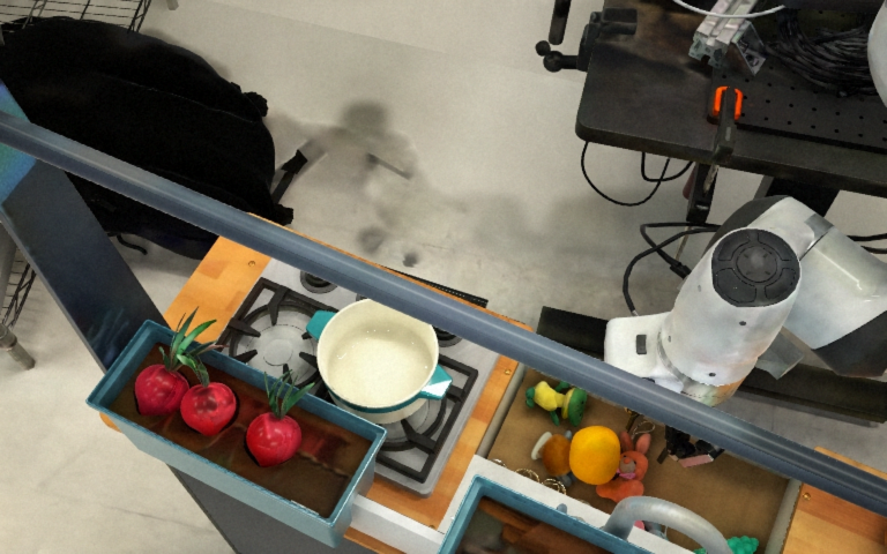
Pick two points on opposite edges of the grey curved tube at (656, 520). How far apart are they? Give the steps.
True size: about 9.3 cm
Edges: (611, 513), (720, 532)
Apparent size = sqrt((720 - 611)^2 + (532 - 513)^2) = 111 px
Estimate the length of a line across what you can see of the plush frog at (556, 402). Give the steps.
True size: about 7.0 cm
Edges: (525, 401), (585, 404)
Apparent size = sqrt((585 - 525)^2 + (404 - 401)^2) = 60 px
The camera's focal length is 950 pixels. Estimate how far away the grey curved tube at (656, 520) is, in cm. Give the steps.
Distance = focal length * true size / apparent size = 950 * 9.3 / 111 = 79.6 cm
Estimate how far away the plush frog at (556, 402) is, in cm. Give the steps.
Distance = focal length * true size / apparent size = 950 * 7.0 / 60 = 110.8 cm
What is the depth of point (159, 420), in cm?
88.0
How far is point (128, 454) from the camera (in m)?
1.61
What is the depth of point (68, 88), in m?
1.80
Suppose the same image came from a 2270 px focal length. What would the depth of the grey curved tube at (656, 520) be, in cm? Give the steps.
Distance = focal length * true size / apparent size = 2270 * 9.3 / 111 = 190.2 cm
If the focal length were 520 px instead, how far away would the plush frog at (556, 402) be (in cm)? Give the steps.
Distance = focal length * true size / apparent size = 520 * 7.0 / 60 = 60.7 cm
